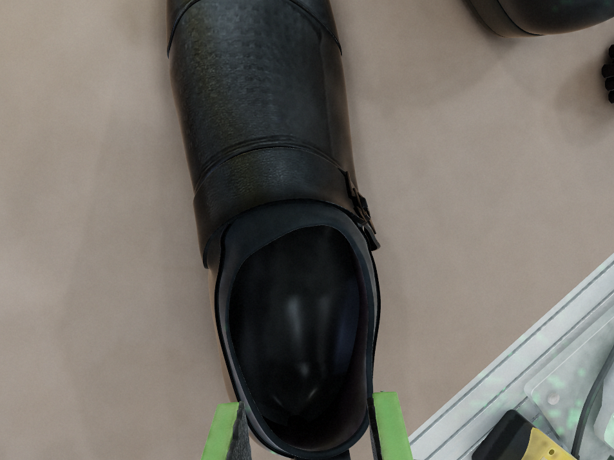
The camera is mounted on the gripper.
From point (480, 434), how far is the black shoe at (294, 226)? In centimeters, please.
Answer: 46 cm
Measure how much further back point (175, 424) is relative to the black shoe at (294, 226). In centimeters, please.
Answer: 11 cm
How far from the camera would you say point (188, 411) is? In centimeters, please.
Answer: 28 cm
